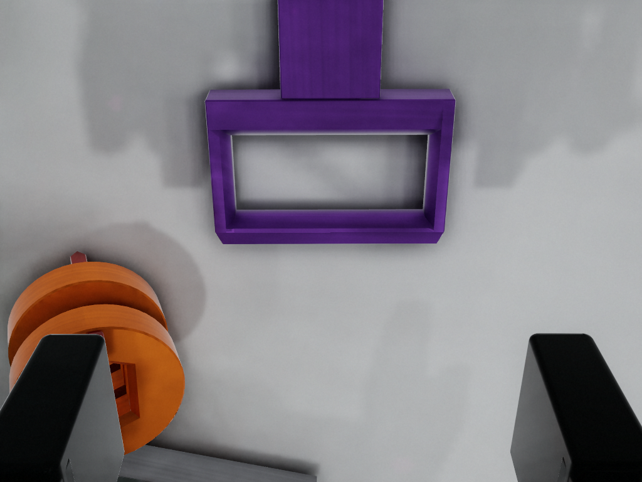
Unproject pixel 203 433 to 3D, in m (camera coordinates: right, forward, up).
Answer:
(-0.026, 0.161, -0.042)

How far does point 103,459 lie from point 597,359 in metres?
0.055

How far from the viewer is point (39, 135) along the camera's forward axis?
128 mm

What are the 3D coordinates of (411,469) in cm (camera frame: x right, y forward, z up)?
(2.0, 16.6, -5.1)

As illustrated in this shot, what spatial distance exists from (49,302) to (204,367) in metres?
0.037

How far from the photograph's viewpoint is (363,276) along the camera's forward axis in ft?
0.465

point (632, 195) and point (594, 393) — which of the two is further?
point (632, 195)

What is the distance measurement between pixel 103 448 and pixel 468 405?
94 millimetres

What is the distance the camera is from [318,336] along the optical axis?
148 millimetres

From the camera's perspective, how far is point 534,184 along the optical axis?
0.435 ft

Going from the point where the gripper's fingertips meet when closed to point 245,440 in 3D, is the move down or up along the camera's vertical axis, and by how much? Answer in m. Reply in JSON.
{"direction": "down", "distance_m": 0.024}

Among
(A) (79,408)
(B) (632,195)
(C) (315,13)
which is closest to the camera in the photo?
(A) (79,408)

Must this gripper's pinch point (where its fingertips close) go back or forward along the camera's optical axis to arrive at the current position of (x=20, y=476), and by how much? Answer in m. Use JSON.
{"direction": "back", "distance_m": 0.019}

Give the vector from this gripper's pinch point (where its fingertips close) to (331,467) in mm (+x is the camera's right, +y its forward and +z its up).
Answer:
(3, 80, -31)

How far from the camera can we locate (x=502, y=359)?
0.151 meters

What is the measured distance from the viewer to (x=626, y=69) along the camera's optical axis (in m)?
0.123

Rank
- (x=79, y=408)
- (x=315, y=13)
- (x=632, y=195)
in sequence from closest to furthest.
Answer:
(x=79, y=408)
(x=315, y=13)
(x=632, y=195)

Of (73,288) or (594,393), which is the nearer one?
(594,393)

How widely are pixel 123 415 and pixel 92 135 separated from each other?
0.160 ft

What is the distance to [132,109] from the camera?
12.6 cm

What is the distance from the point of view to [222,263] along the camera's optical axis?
5.53 inches

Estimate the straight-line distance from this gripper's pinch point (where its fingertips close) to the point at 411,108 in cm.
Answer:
5.5

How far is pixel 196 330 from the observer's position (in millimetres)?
148

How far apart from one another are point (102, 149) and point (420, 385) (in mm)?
79

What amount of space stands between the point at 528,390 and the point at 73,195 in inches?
3.49

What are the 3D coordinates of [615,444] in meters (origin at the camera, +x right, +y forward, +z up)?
(0.027, 0.068, -0.019)

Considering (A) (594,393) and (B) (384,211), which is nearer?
(A) (594,393)
